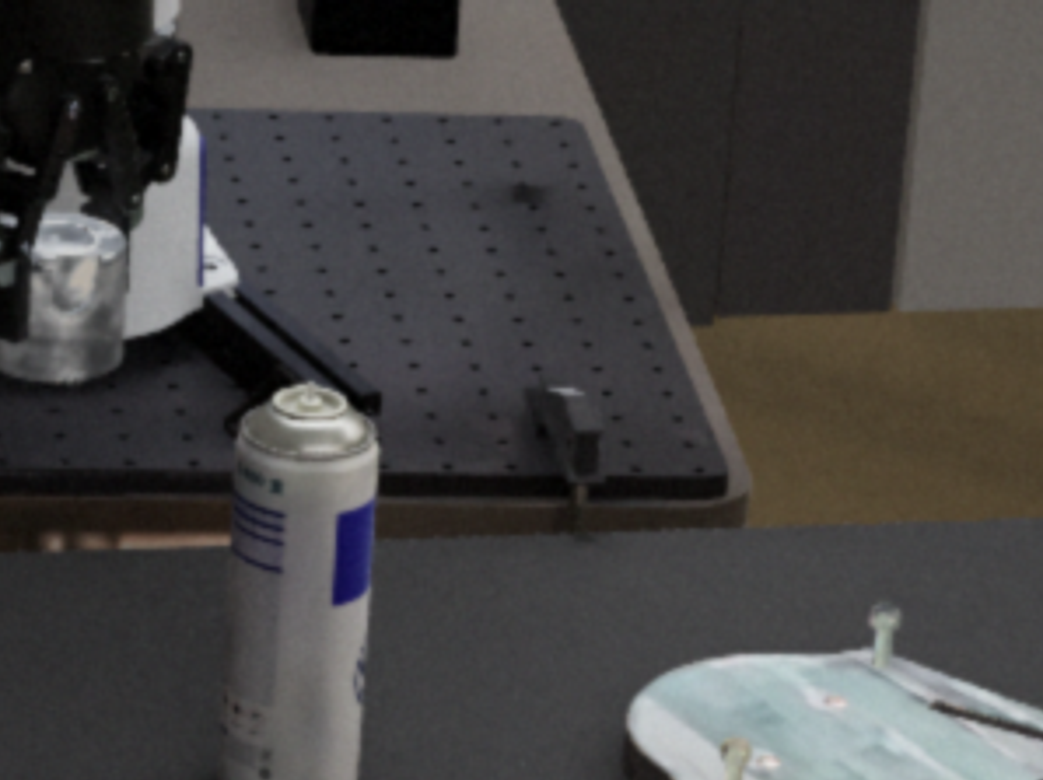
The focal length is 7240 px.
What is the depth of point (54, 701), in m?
3.181
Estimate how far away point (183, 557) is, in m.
3.327
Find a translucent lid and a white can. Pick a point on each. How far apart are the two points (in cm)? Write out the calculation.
Translucent lid: at (96, 299), depth ≈ 291.6 cm
White can: at (313, 508), depth ≈ 303.6 cm
Difference across the image ≈ 11.5 cm
Depth difference = 303.6 − 291.6 = 12.0 cm
Total distance = √(difference across the image² + depth difference²) = √(11.5² + 12.0²) = 16.6 cm
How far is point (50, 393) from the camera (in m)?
3.437
